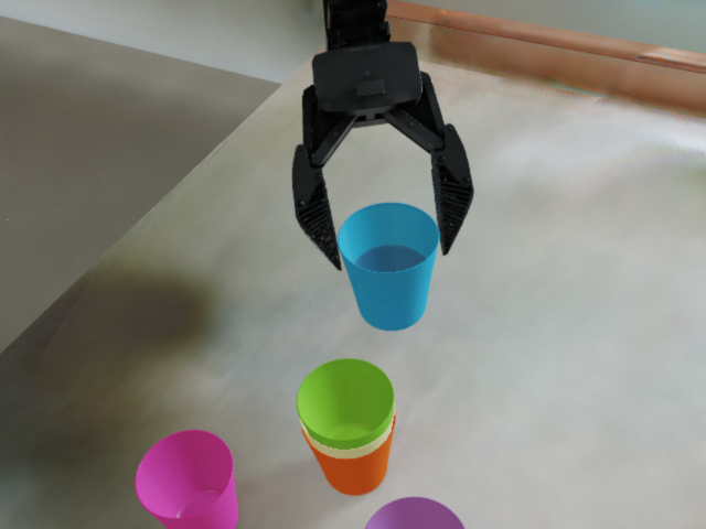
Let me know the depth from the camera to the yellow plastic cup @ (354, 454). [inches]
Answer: The yellow plastic cup @ (354, 454) has a depth from the camera of 23.8 inches.
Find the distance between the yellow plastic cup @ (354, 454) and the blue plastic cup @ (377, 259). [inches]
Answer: The 3D distance between the yellow plastic cup @ (354, 454) and the blue plastic cup @ (377, 259) comes to 6.2 inches.
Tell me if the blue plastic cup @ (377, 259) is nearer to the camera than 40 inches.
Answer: Yes.
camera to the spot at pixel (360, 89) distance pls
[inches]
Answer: As far as I can tell, the spot at pixel (360, 89) is 22.4 inches from the camera.
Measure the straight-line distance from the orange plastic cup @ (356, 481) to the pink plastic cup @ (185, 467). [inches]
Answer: A straight line from the orange plastic cup @ (356, 481) to the pink plastic cup @ (185, 467) would be 5.9 inches long.
